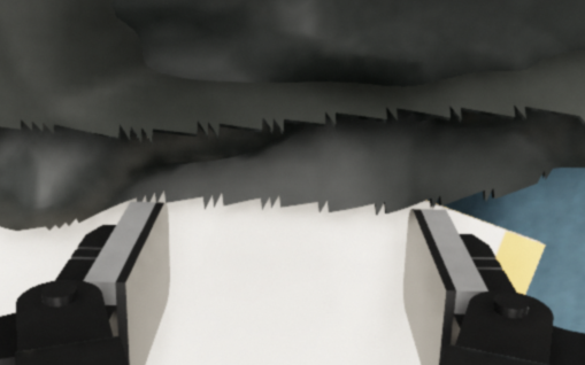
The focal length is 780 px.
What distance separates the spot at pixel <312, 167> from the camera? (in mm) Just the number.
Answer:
164
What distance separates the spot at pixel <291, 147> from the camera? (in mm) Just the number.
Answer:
163
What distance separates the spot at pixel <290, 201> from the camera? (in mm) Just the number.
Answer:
166
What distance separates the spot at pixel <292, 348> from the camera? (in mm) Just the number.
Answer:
176
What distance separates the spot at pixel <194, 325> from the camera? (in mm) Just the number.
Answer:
174
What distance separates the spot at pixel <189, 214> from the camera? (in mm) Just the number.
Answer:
171
